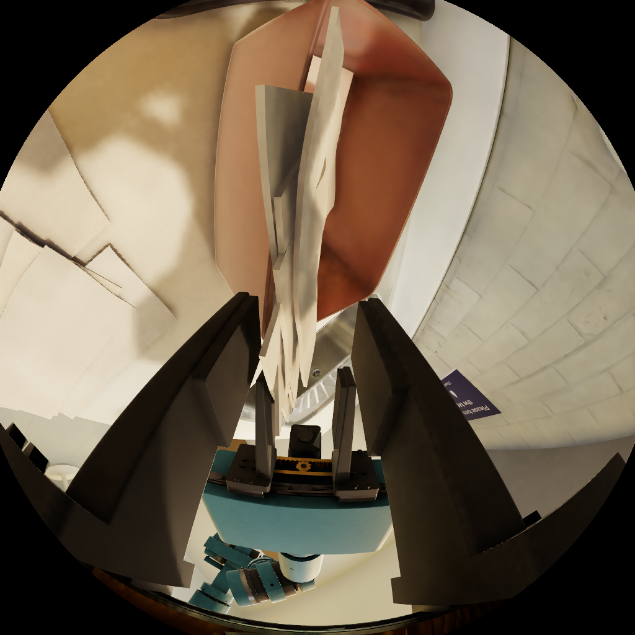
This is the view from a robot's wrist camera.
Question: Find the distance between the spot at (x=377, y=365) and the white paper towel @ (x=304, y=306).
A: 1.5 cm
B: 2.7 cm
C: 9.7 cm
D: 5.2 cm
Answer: B

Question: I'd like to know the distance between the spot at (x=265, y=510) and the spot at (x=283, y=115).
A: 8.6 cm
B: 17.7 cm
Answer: B

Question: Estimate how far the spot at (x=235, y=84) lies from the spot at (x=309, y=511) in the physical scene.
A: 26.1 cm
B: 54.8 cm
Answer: A

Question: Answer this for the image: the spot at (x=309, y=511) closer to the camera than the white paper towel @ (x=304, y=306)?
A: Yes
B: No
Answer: B

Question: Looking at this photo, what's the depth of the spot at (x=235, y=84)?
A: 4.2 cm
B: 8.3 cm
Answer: B

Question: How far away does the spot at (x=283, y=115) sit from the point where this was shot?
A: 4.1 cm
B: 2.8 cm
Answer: B

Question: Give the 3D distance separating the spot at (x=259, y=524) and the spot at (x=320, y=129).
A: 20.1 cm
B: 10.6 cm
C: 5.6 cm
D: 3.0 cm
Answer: A

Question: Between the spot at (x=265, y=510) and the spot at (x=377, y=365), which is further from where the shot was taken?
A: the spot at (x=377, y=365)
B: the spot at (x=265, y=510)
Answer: B

